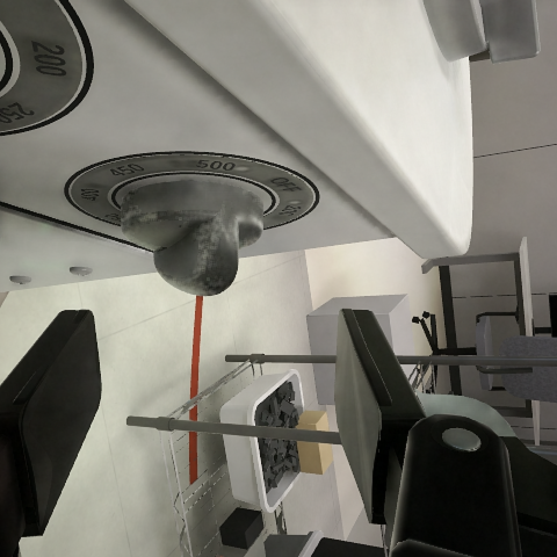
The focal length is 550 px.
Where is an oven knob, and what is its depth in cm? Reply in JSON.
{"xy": [200, 247], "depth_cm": 11.6}
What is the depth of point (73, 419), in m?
0.099
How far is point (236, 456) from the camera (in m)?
1.427
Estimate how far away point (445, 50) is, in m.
0.164
